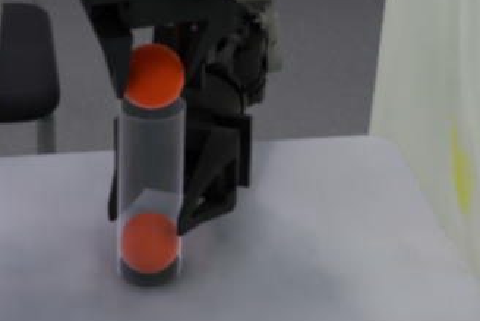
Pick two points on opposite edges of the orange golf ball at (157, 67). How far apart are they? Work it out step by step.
Actual size ≈ 4.1 cm
Edges: (151, 108), (161, 45)
Size in the image = √((161 − 151)² + (108 − 45)²) = 64 px
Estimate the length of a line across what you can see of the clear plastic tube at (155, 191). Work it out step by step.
Actual size ≈ 4.5 cm
Edges: (117, 191), (182, 191)
Size in the image = 182 − 117 = 65 px
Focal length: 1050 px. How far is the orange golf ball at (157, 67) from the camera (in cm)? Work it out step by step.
Distance from the camera = focal length × actual size / size in the image = 1050 × 4.1 / 64 = 67.3 cm
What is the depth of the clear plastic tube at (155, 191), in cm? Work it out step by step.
Distance from the camera = focal length × actual size / size in the image = 1050 × 4.5 / 65 = 72.7 cm
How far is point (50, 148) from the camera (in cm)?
164.2
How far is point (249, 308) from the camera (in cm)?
73.7
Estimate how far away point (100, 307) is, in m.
0.725
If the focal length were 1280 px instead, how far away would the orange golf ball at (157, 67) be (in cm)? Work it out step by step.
Distance from the camera = focal length × actual size / size in the image = 1280 × 4.1 / 64 = 82.0 cm
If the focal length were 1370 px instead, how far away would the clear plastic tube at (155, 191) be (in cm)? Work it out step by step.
Distance from the camera = focal length × actual size / size in the image = 1370 × 4.5 / 65 = 94.8 cm
